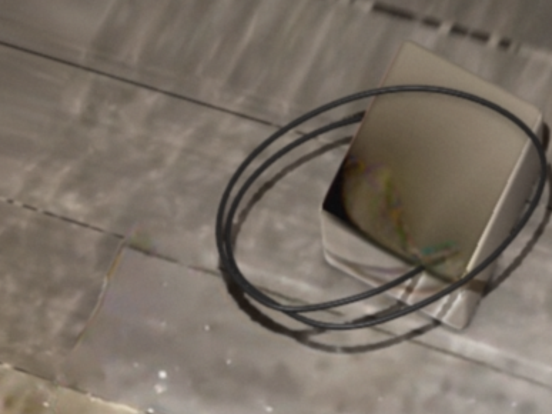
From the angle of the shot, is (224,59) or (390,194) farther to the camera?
(224,59)

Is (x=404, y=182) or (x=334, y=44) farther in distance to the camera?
(x=334, y=44)

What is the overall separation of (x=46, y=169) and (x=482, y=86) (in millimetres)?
449

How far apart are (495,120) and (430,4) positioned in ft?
0.837

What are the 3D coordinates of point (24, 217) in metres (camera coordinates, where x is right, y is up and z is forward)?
(-0.249, -0.011, 2.483)

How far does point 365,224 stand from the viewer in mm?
2333

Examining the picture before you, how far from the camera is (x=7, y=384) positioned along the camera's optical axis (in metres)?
2.369

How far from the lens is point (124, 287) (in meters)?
2.425

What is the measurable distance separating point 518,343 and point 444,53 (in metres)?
0.361

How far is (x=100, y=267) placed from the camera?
8.008 feet

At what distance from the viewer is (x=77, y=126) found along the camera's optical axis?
8.352 ft

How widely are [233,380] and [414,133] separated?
0.293 metres

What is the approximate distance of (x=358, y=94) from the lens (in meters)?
2.414

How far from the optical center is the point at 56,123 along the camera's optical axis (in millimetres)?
2550

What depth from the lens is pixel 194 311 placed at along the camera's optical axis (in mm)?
2403

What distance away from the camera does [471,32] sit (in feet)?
8.472

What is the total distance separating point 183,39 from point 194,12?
38 millimetres

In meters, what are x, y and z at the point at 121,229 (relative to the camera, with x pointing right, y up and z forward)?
(-0.152, -0.022, 2.466)

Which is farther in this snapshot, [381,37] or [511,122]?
[381,37]

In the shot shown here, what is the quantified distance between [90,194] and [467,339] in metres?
0.412

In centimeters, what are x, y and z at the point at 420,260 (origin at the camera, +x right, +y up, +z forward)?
(13.3, -4.9, 230.9)
